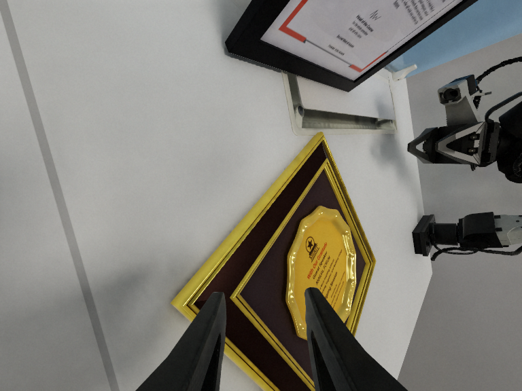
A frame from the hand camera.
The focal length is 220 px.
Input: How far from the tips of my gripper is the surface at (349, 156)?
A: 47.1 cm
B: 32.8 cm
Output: B
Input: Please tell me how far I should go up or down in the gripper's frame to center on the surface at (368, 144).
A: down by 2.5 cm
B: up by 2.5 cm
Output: A
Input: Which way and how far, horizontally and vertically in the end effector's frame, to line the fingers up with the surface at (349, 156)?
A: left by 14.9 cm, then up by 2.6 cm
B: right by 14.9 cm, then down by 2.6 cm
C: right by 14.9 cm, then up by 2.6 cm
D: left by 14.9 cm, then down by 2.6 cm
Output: B
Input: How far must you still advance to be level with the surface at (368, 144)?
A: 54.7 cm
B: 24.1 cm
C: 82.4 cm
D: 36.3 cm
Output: D
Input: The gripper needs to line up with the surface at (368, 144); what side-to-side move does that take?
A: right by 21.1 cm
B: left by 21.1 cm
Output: A
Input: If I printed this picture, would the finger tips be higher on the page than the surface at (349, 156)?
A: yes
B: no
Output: B
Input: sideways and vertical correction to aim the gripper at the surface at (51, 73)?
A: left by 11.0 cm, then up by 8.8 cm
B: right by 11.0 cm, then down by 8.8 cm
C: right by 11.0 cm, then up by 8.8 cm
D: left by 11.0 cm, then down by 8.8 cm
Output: A
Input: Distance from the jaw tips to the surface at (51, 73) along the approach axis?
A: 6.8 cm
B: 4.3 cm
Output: A
